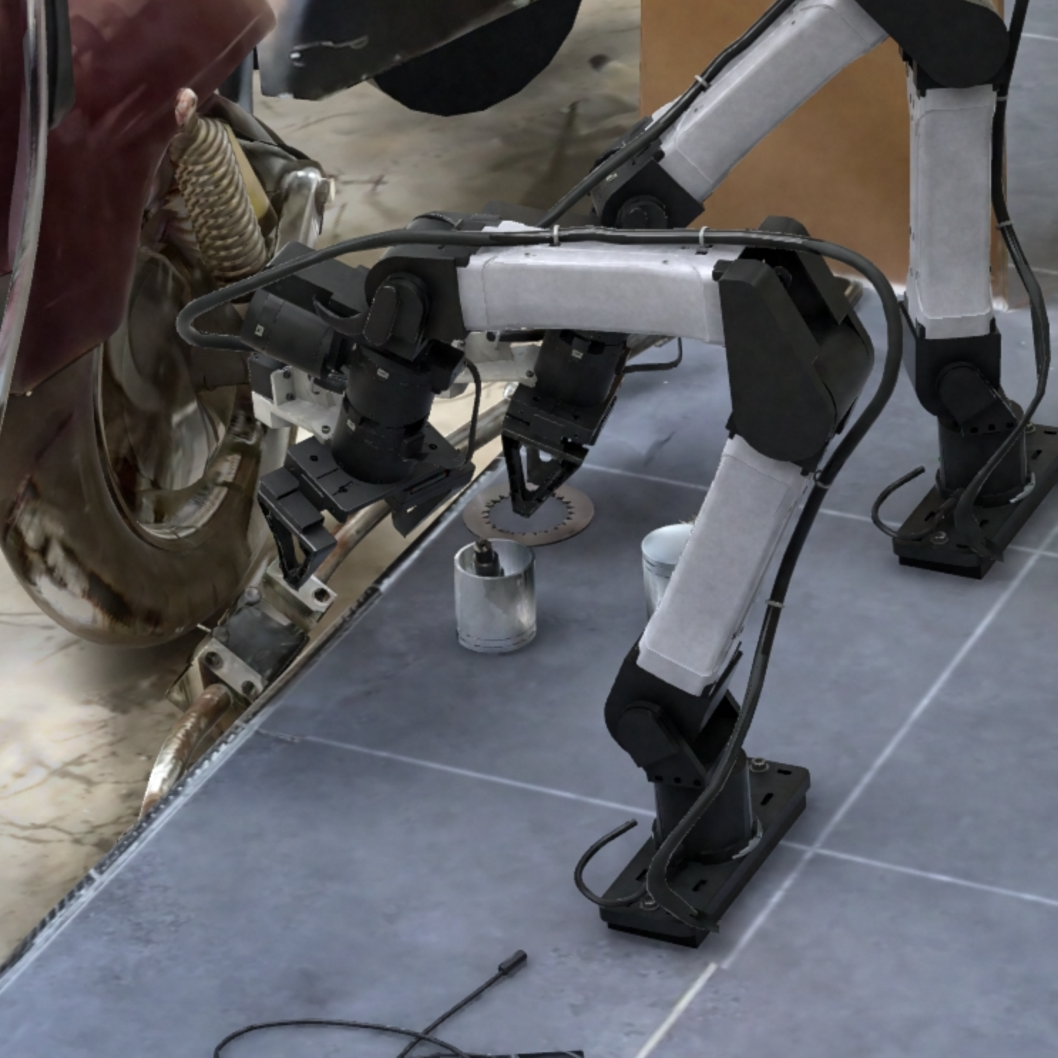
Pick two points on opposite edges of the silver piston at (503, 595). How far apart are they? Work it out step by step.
Real span ~ 5.6 cm
Endpoints: (456, 595), (535, 595)
Apparent span = 535 - 456 = 79 px
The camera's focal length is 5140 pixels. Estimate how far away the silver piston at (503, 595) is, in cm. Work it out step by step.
Depth = focal length * real span / apparent span = 5140 * 5.6 / 79 = 364.4 cm
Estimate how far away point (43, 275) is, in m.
3.651
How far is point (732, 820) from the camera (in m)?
3.328
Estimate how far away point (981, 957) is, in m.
3.265
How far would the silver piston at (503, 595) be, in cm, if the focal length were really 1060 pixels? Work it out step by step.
Depth = focal length * real span / apparent span = 1060 * 5.6 / 79 = 75.1 cm
